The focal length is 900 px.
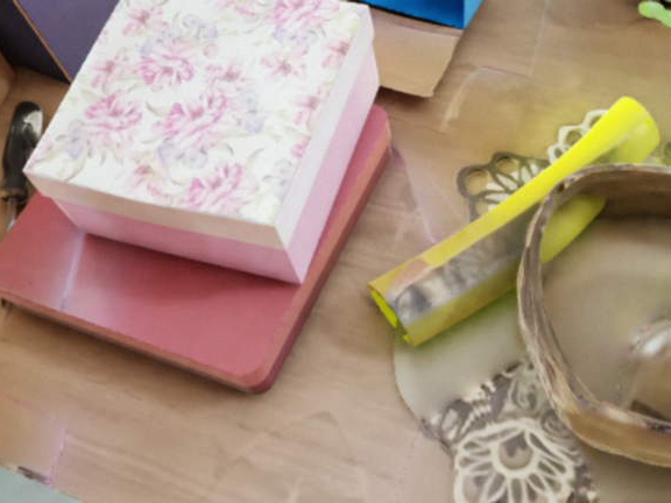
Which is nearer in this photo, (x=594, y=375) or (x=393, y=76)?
(x=594, y=375)

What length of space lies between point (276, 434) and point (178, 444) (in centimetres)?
6.9

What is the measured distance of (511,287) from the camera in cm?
62.1

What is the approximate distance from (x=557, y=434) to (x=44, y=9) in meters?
0.513

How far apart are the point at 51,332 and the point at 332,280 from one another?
217mm

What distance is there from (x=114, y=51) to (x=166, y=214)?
135 mm

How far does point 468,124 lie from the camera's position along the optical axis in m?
0.708

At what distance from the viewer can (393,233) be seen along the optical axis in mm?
675

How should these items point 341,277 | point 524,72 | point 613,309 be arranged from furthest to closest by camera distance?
point 524,72, point 341,277, point 613,309

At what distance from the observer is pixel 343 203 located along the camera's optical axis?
2.097ft

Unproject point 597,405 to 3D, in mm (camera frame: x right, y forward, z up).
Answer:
(148, 506, -87)

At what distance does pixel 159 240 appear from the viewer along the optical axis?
62.7 cm

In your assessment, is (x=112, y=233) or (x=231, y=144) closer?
(x=231, y=144)

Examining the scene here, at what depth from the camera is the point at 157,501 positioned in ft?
2.009

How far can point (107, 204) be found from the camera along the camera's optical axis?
0.590 meters

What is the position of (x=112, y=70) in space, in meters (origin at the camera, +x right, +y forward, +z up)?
(-0.152, 0.620, 0.124)

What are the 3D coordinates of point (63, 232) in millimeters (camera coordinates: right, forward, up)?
(-200, 669, 14)

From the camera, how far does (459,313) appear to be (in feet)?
1.998

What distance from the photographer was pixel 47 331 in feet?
2.256

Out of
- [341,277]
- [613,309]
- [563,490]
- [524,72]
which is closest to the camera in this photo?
[563,490]

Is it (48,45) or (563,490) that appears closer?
(563,490)

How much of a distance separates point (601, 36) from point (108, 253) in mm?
423

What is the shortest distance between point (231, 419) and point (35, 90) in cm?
36.6
